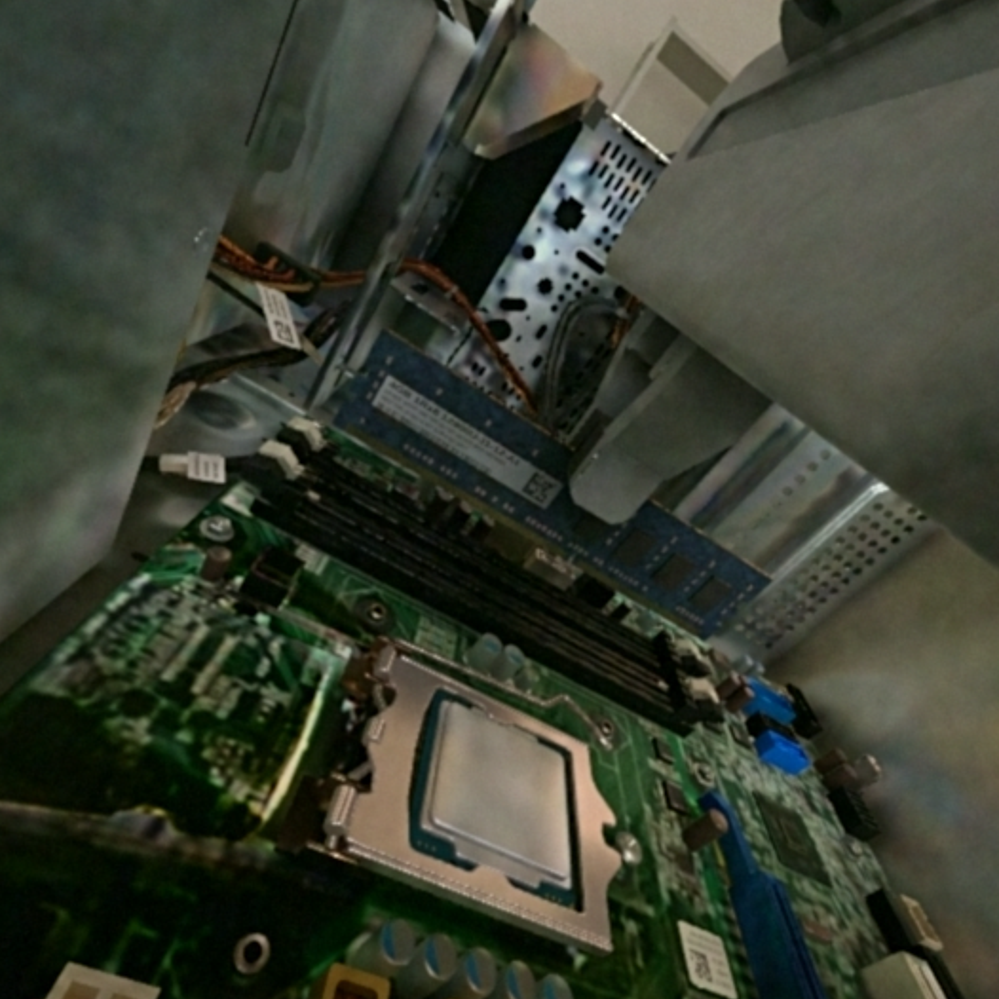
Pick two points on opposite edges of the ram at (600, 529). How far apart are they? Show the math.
True span: about 13.3 cm
Endpoints: (357, 374), (734, 615)
Span in pixels = sqrt((734 - 357)^2 + (615 - 374)^2) = 447 px
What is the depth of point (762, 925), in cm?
12.8
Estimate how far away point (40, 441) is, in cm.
7.5
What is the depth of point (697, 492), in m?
0.234
